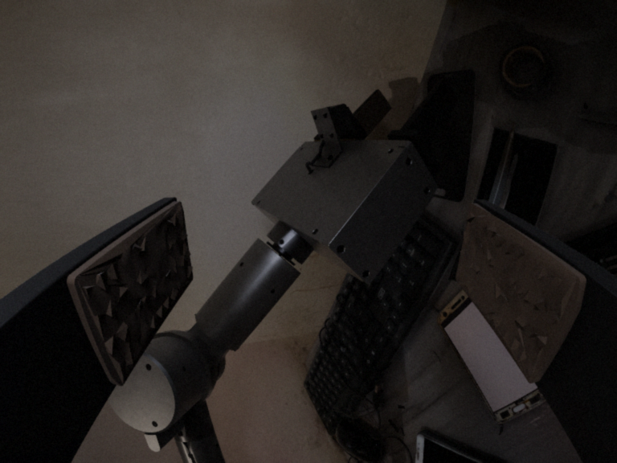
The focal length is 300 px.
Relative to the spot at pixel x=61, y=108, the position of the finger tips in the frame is lower.
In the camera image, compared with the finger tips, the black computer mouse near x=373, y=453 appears lower.
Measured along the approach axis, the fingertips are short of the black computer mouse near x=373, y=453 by 142mm.
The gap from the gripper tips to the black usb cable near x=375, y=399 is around 380mm.
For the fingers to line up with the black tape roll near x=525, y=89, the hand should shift 172mm to the right.
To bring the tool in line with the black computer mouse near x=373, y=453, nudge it right.
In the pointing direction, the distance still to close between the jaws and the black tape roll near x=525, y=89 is 143mm.
